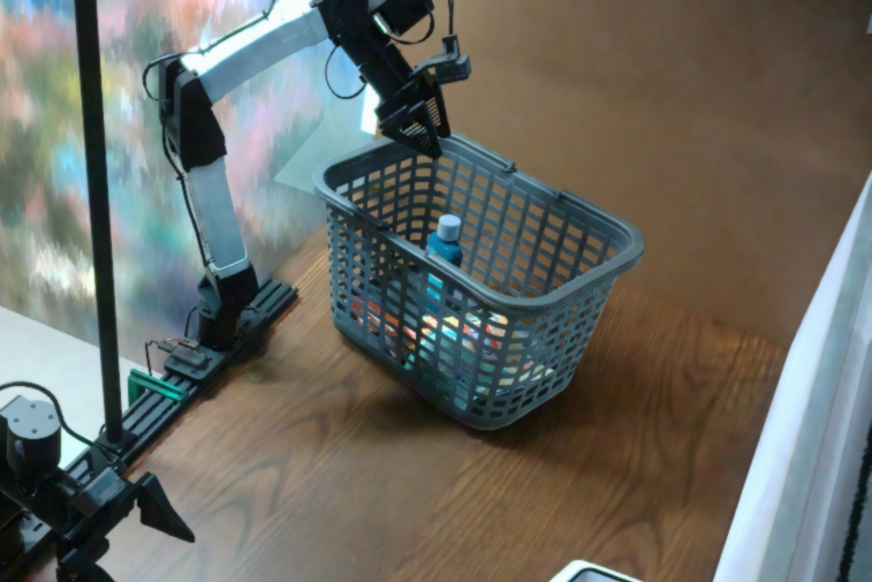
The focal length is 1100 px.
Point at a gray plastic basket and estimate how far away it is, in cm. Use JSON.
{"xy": [401, 299], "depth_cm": 155.5}
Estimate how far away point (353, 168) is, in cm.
165.6
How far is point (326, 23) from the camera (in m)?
1.389
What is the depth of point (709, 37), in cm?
163.5
